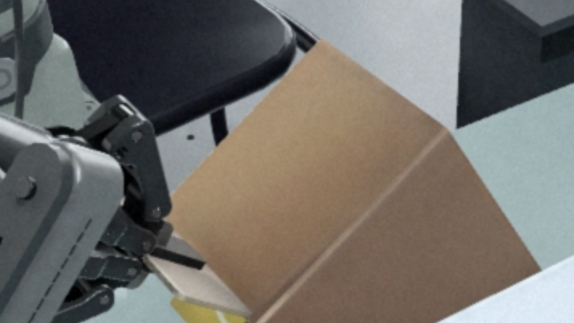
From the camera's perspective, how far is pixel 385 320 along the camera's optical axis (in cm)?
67.1

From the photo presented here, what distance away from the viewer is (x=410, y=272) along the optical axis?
0.66 metres

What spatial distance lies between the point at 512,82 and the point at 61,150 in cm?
92.0

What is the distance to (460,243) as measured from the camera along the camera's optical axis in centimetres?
67.5

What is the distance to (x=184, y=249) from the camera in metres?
0.62

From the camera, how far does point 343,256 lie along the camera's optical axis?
619 mm

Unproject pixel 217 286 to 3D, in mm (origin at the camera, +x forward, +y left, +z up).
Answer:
(618, 34, -62)

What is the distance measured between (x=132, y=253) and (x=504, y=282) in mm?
236

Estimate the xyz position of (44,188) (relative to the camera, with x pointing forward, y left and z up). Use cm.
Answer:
(43.6, 8.5, -1.0)

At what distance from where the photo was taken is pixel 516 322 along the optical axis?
28.9 cm

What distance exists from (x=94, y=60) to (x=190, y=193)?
676mm

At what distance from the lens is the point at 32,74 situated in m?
0.92

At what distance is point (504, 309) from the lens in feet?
0.96

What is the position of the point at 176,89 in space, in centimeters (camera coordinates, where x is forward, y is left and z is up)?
(126.9, 11.2, 7.3)

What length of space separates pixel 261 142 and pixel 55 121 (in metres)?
0.34

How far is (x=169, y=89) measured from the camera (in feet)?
4.17

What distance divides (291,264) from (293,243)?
12 millimetres

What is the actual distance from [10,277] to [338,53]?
0.28m
